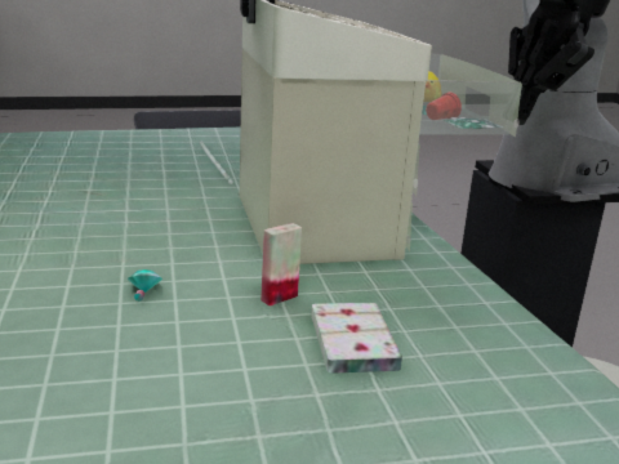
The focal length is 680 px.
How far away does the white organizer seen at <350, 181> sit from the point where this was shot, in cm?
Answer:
67.1 centimeters.
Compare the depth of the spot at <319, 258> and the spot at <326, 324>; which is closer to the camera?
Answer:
The spot at <326, 324>.
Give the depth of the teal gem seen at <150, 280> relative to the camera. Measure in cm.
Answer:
61.4 centimeters.
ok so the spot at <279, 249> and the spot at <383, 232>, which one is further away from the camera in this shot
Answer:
The spot at <383, 232>.
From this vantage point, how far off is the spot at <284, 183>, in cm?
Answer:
65.7 centimeters.
